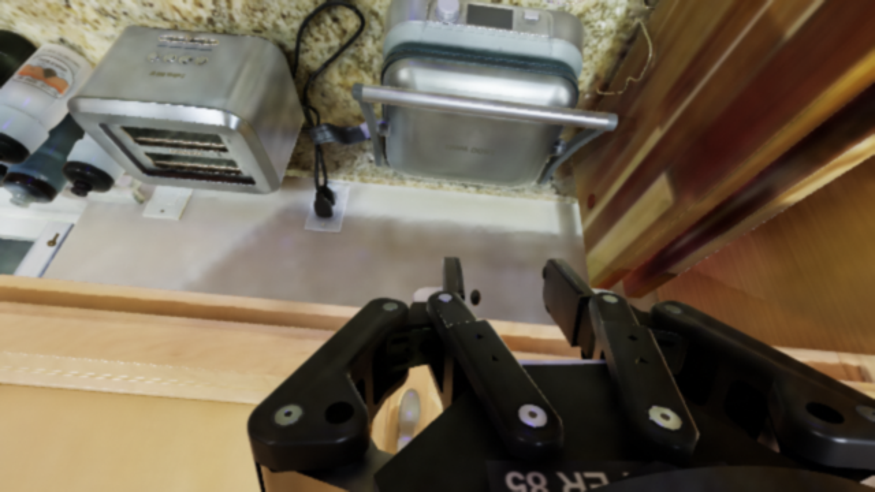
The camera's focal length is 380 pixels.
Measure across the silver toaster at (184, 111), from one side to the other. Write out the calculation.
Real span ≈ 24.7 cm
Opposite edges: (179, 186), (191, 31)
Span in the image = √((191 − 179)² + (186 − 31)²) = 155 px
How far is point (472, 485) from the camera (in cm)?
6.6
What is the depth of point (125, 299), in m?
0.32
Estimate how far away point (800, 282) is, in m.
0.44
